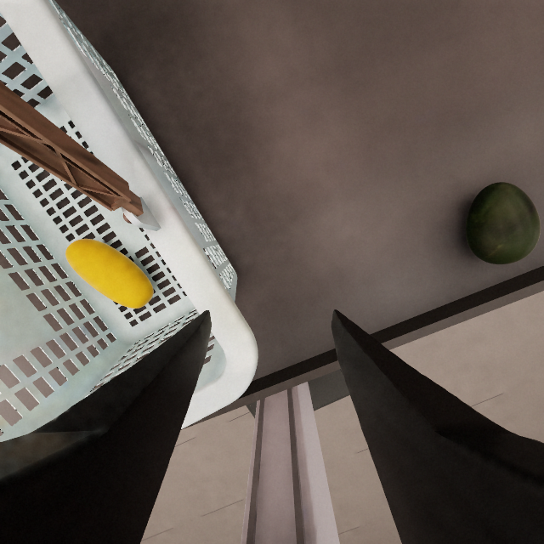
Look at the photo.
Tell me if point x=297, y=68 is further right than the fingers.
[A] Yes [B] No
A

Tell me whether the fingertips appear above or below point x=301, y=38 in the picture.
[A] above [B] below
B

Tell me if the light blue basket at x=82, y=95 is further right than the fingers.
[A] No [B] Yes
A

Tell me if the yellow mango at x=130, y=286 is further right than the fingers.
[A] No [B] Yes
A

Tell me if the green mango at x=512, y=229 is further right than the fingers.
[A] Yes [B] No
A

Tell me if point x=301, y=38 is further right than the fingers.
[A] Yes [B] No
A

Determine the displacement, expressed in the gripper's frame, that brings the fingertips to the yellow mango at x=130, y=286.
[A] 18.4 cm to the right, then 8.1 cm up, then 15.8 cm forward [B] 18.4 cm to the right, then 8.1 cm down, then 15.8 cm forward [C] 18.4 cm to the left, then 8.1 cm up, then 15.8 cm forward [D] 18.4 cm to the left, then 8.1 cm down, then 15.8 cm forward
D

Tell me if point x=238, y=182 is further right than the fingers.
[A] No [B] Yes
A

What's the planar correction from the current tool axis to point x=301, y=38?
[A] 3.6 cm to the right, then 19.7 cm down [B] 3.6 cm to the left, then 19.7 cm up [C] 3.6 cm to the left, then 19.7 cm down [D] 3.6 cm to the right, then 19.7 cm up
D

